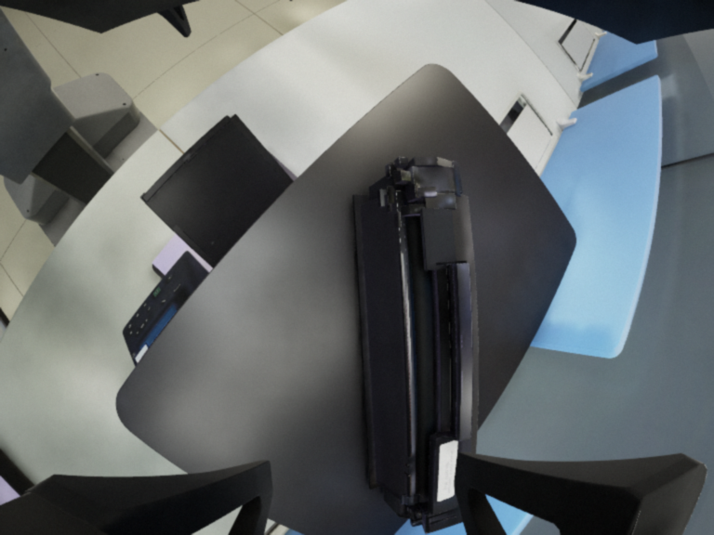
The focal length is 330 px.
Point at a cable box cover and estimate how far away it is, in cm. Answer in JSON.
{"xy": [580, 34], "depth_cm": 88.1}
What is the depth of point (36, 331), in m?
0.326
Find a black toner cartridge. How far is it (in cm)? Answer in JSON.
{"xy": [408, 424], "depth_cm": 19.1}
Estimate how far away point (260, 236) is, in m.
0.215
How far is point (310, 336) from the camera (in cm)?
22.3
